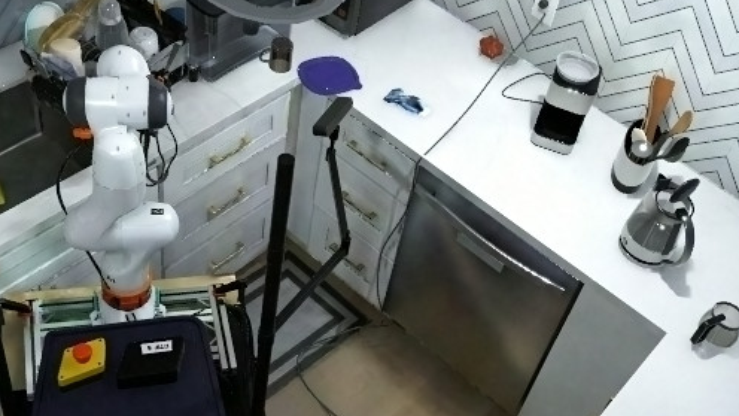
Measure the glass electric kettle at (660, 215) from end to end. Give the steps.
Physical span ~ 24.7 cm
Edges: (653, 263), (667, 177)
Apparent span = sqrt((667 - 653)**2 + (263 - 177)**2) = 87 px
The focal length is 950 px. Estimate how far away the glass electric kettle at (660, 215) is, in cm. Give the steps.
Depth = focal length * physical span / apparent span = 950 * 24.7 / 87 = 269.7 cm
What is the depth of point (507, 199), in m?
2.773
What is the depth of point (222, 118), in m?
2.788
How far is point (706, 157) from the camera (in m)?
2.944
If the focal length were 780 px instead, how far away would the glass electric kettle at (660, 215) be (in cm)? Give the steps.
Depth = focal length * physical span / apparent span = 780 * 24.7 / 87 = 221.4 cm
